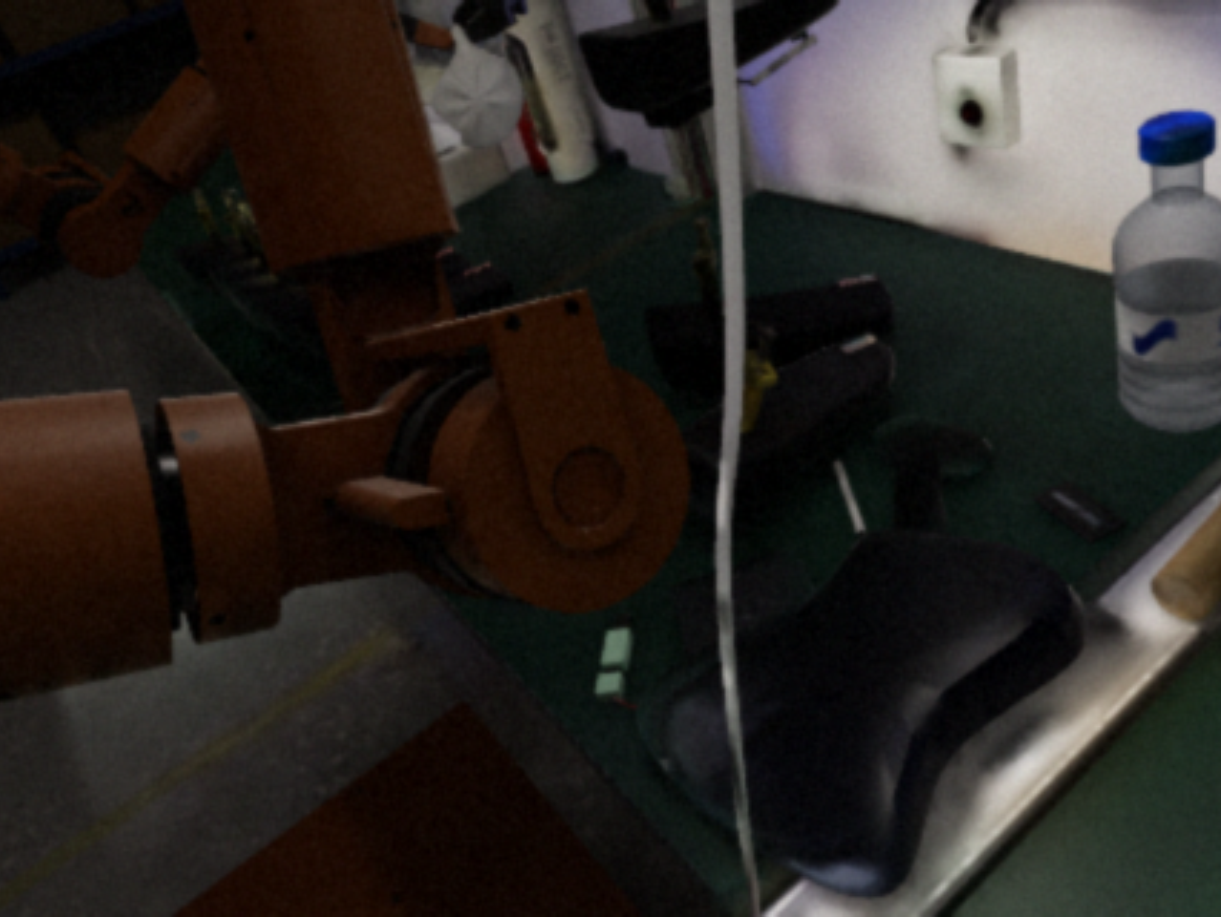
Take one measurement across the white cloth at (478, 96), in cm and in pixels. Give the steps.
True span ≈ 8.2 cm
Opposite edges: (465, 145), (491, 54)
Apparent span = sqrt((491 - 465)^2 + (145 - 54)^2) = 95 px
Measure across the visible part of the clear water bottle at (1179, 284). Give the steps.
True span ≈ 16.1 cm
Opposite edges: (1179, 166), (1179, 432)
Apparent span = 432 - 166 = 266 px
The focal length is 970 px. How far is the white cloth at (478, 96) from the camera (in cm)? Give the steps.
Distance from the camera = focal length * true span / apparent span = 970 * 8.2 / 95 = 83.7 cm
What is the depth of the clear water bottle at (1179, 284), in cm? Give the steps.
Distance from the camera = focal length * true span / apparent span = 970 * 16.1 / 266 = 58.7 cm
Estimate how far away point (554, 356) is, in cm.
27.1
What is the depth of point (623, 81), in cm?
59.9
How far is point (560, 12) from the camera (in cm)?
116.5
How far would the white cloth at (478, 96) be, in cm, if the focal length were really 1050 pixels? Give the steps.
Distance from the camera = focal length * true span / apparent span = 1050 * 8.2 / 95 = 90.6 cm
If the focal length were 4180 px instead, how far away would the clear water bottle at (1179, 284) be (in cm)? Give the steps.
Distance from the camera = focal length * true span / apparent span = 4180 * 16.1 / 266 = 253.0 cm
